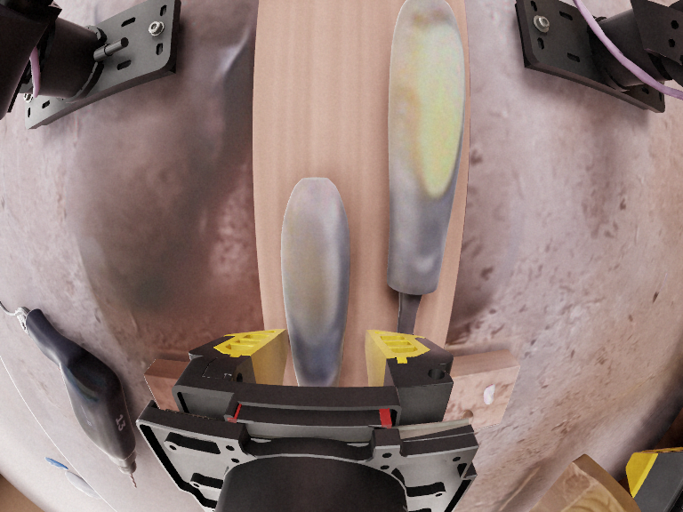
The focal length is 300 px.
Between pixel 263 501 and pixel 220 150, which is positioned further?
pixel 220 150

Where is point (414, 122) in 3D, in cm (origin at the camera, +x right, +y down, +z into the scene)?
(2.9, -5.3, 10.7)

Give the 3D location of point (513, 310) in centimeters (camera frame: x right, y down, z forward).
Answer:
(15.8, 5.0, 23.9)

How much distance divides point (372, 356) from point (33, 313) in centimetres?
41.5

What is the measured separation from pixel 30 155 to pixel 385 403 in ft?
1.343

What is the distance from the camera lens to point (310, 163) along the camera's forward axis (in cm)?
14.3

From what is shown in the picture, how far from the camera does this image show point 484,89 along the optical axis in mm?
184

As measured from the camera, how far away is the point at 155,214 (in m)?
0.213

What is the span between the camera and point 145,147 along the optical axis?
0.642 feet

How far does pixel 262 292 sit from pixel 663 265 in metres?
0.477

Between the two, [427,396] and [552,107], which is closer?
[427,396]

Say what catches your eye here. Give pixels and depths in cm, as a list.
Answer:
- dark corded drill (104, 428): 22.8 cm

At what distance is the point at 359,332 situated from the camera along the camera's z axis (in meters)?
0.173

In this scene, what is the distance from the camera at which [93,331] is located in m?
0.251

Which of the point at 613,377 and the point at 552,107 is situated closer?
the point at 552,107

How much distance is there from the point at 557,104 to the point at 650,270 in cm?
25.7

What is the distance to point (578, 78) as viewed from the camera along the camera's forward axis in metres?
0.157

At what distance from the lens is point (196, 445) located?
0.212ft
